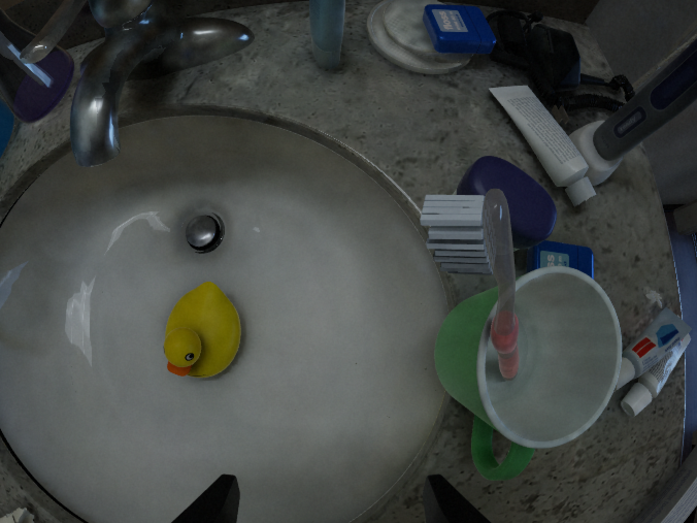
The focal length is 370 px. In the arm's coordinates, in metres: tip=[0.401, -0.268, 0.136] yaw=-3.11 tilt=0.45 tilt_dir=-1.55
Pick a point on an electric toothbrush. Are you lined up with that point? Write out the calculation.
Electric toothbrush: at (671, 94)
Going straight down, the gripper lands at: (331, 385)
Error right in the picture ~ 0.200 m
Error up in the picture ~ 0.164 m
Picture right, in the arm's axes = (cos(yaw), sin(yaw)) = (cos(-3.11), sin(-3.11)) = (-1.000, -0.032)
Picture up, in the arm's axes = (-sin(yaw), cos(yaw)) = (0.032, -1.000)
Move = error right * picture right + error up * picture up = 0.200 * (-1.000, -0.032) + 0.164 * (0.032, -1.000) = (-0.195, -0.170) m
Goal = tip + move = (0.401, -0.268) + (-0.195, -0.170) = (0.206, -0.438) m
Length of the move = sqrt((-0.195)**2 + (-0.170)**2) = 0.259 m
Lined up (within 0.02 m)? 0.259 >= 0.02, so no
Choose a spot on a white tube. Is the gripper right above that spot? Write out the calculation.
White tube: at (518, 101)
Going straight down, the gripper lands at: (331, 385)
Error right in the picture ~ 0.143 m
Error up in the picture ~ 0.209 m
Picture right, in the arm's axes = (cos(yaw), sin(yaw)) = (cos(-3.11), sin(-3.11)) = (-1.000, -0.032)
Picture up, in the arm's axes = (-sin(yaw), cos(yaw)) = (0.032, -1.000)
Move = error right * picture right + error up * picture up = 0.143 * (-1.000, -0.032) + 0.209 * (0.032, -1.000) = (-0.136, -0.214) m
Goal = tip + move = (0.401, -0.268) + (-0.136, -0.214) = (0.265, -0.482) m
Length of the move = sqrt((-0.136)**2 + (-0.214)**2) = 0.254 m
Lined up (within 0.02 m)? 0.254 >= 0.02, so no
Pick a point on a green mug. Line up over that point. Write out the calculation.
Green mug: at (556, 348)
Going straight down, the gripper lands at: (331, 385)
Error right in the picture ~ 0.126 m
Error up in the picture ~ 0.032 m
Picture right, in the arm's axes = (cos(yaw), sin(yaw)) = (cos(-3.11), sin(-3.11)) = (-1.000, -0.032)
Picture up, in the arm's axes = (-sin(yaw), cos(yaw)) = (0.032, -1.000)
Move = error right * picture right + error up * picture up = 0.126 * (-1.000, -0.032) + 0.032 * (0.032, -1.000) = (-0.125, -0.036) m
Goal = tip + move = (0.401, -0.268) + (-0.125, -0.036) = (0.276, -0.304) m
Length of the move = sqrt((-0.125)**2 + (-0.036)**2) = 0.130 m
Lined up already (within 0.02 m)? 0.130 >= 0.02, so no
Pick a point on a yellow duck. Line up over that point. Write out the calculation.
Yellow duck: at (197, 344)
Going straight down, the gripper lands at: (331, 385)
Error right in the picture ~ -0.110 m
Error up in the picture ~ 0.034 m
Picture right, in the arm's axes = (cos(yaw), sin(yaw)) = (cos(-3.11), sin(-3.11)) = (-1.000, -0.032)
Picture up, in the arm's axes = (-sin(yaw), cos(yaw)) = (0.032, -1.000)
Move = error right * picture right + error up * picture up = -0.110 * (-1.000, -0.032) + 0.034 * (0.032, -1.000) = (0.111, -0.030) m
Goal = tip + move = (0.401, -0.268) + (0.111, -0.030) = (0.512, -0.298) m
Length of the move = sqrt(0.111**2 + (-0.030)**2) = 0.115 m
Lined up already (within 0.02 m)? 0.115 >= 0.02, so no
